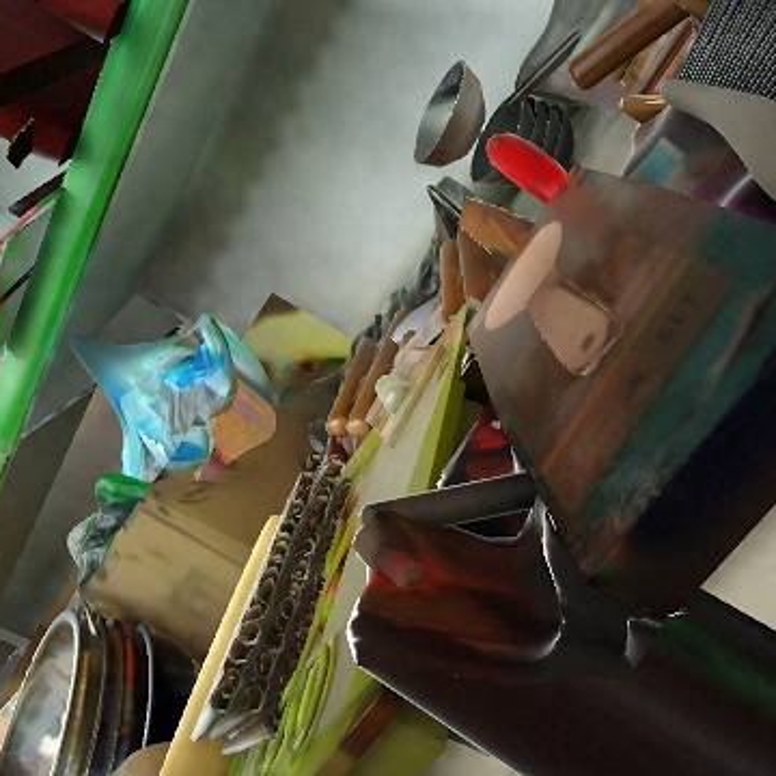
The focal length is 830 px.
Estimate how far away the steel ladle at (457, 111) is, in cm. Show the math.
True size ≈ 8.0 cm
Opposite edges: (431, 165), (476, 75)
Apparent size = √((476 − 431)² + (165 − 75)²) = 101 px
Distance from the camera = focal length × true size / apparent size = 830 × 8.0 / 101 = 65.7 cm
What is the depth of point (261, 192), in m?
0.979
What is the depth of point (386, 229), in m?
0.991
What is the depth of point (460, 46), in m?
0.858
